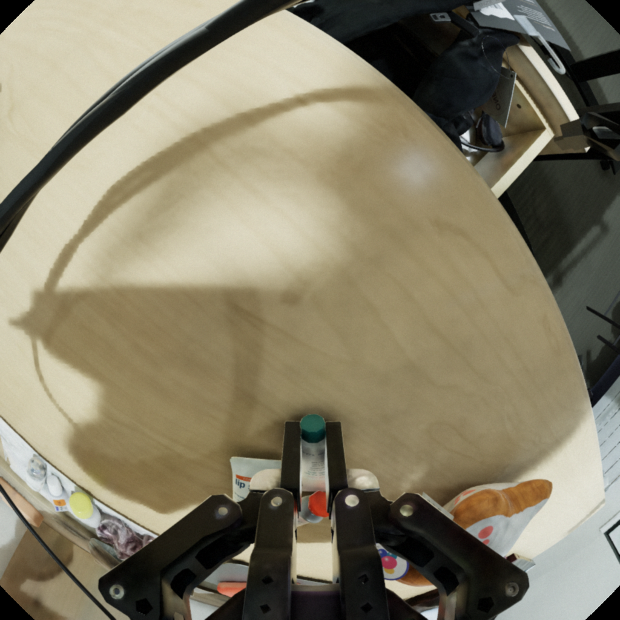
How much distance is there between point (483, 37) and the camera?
11.2 cm

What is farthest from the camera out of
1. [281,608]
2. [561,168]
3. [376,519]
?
[561,168]

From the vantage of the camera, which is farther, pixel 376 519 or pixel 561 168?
pixel 561 168

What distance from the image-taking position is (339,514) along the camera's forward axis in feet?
0.247

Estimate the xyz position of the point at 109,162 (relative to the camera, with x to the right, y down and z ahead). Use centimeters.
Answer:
(-8.0, -5.9, 8.4)

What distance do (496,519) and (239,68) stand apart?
0.243 m

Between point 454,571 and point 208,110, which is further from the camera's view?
point 208,110

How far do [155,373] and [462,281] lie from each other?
0.142 m

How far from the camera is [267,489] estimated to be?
9.0 centimetres

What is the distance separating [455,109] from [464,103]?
0.011 metres

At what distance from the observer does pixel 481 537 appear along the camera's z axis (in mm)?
106

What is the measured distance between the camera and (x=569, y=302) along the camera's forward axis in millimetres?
913

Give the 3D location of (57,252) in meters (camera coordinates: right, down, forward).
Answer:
(-0.120, -0.028, 0.097)

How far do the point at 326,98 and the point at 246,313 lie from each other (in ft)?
0.277

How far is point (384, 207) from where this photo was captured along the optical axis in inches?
3.67

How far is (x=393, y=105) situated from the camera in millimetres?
79

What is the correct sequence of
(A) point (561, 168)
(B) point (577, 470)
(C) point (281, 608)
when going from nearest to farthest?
(C) point (281, 608)
(B) point (577, 470)
(A) point (561, 168)

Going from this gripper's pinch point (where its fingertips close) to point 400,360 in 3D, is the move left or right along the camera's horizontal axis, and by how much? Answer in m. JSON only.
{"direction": "right", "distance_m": 0.037}

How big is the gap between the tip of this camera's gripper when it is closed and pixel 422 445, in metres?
0.064

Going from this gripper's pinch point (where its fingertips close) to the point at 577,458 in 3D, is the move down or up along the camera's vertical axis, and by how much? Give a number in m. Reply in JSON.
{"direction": "down", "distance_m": 0.090}

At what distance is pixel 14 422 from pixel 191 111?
1.021ft

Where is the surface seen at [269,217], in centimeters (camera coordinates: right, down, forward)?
(-1.4, -3.2, 9.5)

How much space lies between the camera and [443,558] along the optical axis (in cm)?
5.8

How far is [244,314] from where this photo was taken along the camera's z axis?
109mm

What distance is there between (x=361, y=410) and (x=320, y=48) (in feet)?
0.497

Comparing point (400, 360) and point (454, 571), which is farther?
point (400, 360)

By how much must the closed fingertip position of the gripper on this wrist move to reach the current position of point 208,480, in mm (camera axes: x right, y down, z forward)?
(-66, 49, 26)
